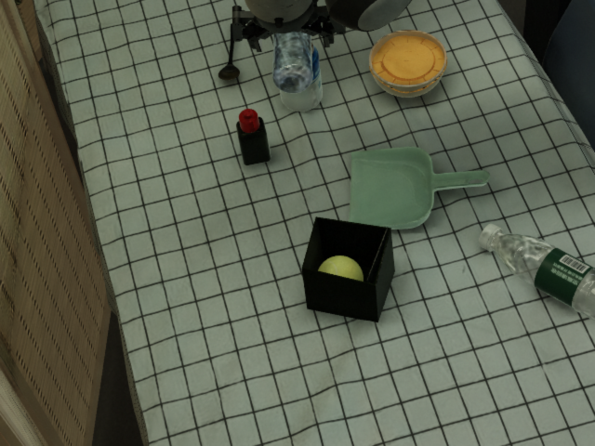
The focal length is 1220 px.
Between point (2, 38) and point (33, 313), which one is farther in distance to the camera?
point (33, 313)

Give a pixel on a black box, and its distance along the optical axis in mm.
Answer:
(324, 232), 1641 mm

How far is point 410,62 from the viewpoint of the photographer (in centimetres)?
183.8

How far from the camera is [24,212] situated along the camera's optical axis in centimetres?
200.1

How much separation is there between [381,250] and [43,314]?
75.7 cm

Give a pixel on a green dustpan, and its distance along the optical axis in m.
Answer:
(400, 190), 1.755 m

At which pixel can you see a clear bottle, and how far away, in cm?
(537, 255), 161.0 cm

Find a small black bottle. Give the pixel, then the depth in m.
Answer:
(250, 145), 1.767 m

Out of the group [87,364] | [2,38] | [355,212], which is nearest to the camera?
[355,212]

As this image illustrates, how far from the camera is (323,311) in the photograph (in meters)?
1.648

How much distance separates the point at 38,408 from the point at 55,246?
29.6 centimetres

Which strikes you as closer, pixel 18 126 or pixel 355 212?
pixel 355 212

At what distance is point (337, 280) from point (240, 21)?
35.4cm

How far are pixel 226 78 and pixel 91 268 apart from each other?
0.665 metres

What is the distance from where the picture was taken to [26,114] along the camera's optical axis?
78.94 inches

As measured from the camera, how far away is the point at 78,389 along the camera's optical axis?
7.559 feet

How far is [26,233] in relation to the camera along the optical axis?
2.010m

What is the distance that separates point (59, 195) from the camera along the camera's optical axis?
2189 mm

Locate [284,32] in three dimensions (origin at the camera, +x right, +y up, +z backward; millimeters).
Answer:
(-16, 239, -1522)

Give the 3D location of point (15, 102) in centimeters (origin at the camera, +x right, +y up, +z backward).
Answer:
(-45.3, 19.3, -195.1)

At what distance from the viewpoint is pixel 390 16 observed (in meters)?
1.363
